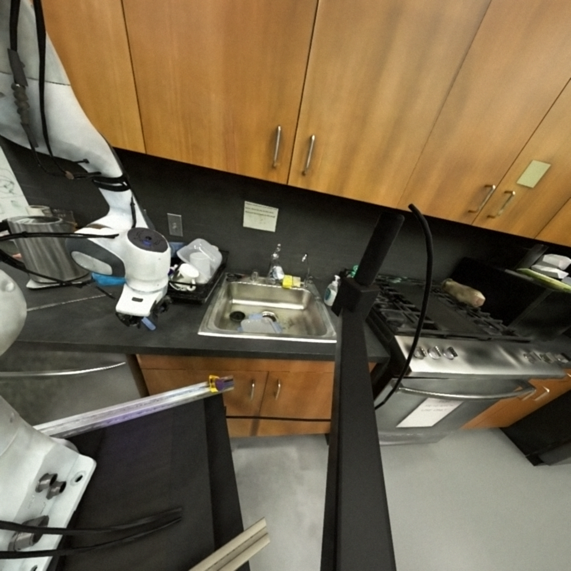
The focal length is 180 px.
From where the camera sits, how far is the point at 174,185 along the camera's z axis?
33.57 inches

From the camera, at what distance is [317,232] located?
1.04 m

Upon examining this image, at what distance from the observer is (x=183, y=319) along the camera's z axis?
0.67 m

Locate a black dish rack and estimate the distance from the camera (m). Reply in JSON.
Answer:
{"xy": [194, 284], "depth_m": 0.661}

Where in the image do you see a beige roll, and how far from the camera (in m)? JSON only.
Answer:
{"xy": [453, 289], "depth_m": 1.091}

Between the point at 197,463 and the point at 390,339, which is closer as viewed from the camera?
the point at 197,463

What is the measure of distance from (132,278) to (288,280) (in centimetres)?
72.8

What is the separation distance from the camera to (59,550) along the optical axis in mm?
206

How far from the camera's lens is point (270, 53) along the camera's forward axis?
1.574 feet

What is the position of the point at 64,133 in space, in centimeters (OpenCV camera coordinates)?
(-31.7, -21.8, 25.4)

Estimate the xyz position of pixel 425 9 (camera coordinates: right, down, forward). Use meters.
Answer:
(0.368, -0.729, 0.467)

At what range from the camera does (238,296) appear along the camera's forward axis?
1020 millimetres

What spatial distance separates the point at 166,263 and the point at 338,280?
100.5cm

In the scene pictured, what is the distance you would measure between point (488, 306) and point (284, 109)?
1.46 metres

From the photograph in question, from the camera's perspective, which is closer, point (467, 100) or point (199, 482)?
point (199, 482)

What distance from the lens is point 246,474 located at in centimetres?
95.3

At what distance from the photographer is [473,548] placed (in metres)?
0.88

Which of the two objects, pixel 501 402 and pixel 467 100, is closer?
pixel 467 100

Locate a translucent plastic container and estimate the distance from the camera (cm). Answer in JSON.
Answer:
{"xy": [189, 253], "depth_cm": 73.1}

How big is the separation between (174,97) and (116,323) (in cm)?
71.4
